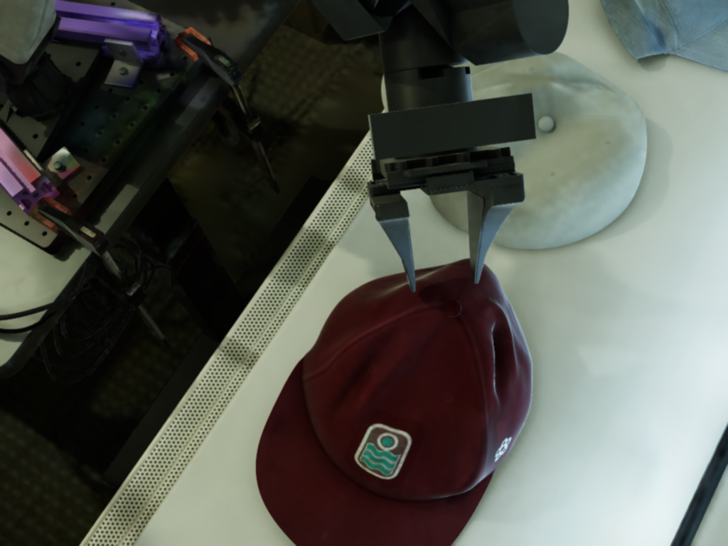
Kindly provide the distance between the cord at pixel (x=8, y=316) and pixel (x=213, y=387). (in centimetres) No need to be exact. Format: JSON -> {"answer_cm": 23}
Could you estimate how far the cord at pixel (x=8, y=316) is from the camera, in centimetres? No need to be exact. Format: JSON -> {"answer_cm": 82}
Which is further off, pixel (x=213, y=387) or pixel (x=623, y=203)? Format: JSON -> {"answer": "pixel (x=213, y=387)"}
Distance of pixel (x=99, y=204) from the lens, in centimetres? No need to be exact. Format: JSON -> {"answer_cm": 89}
At what distance from the camera does pixel (x=242, y=507) appear, in centimetres? No need to be exact. Format: JSON -> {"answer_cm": 71}
Estimate the distance from the camera to pixel (x=197, y=141). (in centimetres) No need to be exact. Format: JSON -> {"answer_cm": 181}
